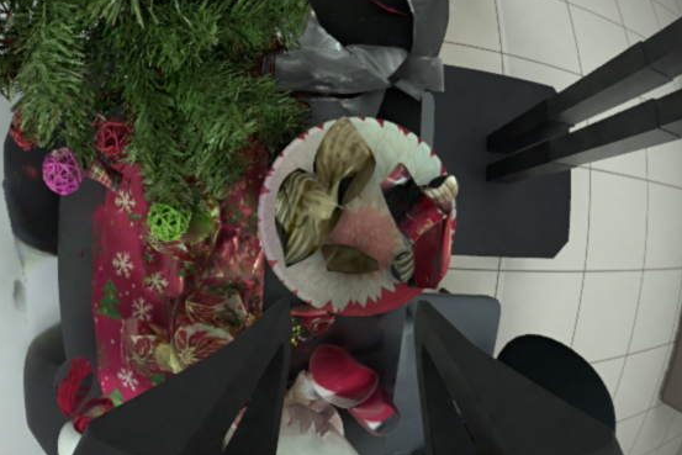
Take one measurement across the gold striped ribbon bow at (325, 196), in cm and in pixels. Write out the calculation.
Physical size ≈ 9.7 cm
Edges: (323, 136), (328, 271)
Size in pixels = sqrt((328 - 323)^2 + (271 - 136)^2) = 135 px
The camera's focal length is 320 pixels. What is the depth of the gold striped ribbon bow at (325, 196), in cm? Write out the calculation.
Depth = focal length * physical size / size in pixels = 320 * 9.7 / 135 = 23.0 cm
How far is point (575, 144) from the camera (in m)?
0.494
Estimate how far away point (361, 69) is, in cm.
39.6
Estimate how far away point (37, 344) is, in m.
0.366
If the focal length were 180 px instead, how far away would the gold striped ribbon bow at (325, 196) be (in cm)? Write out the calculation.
Depth = focal length * physical size / size in pixels = 180 * 9.7 / 135 = 12.9 cm
